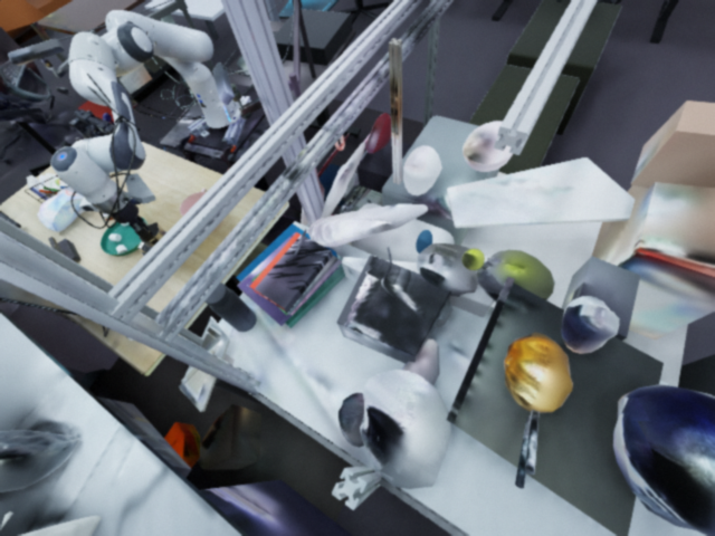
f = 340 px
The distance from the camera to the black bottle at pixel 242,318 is 1043 mm.
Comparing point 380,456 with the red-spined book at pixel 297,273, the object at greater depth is the red-spined book at pixel 297,273.
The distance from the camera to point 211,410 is 1690 mm.
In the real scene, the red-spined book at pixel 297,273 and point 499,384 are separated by 609 mm, point to point.
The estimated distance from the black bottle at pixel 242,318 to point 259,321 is 93 mm.
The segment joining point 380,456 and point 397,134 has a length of 925 mm.
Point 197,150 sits 1627 mm from the camera.
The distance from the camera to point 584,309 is 629 mm.
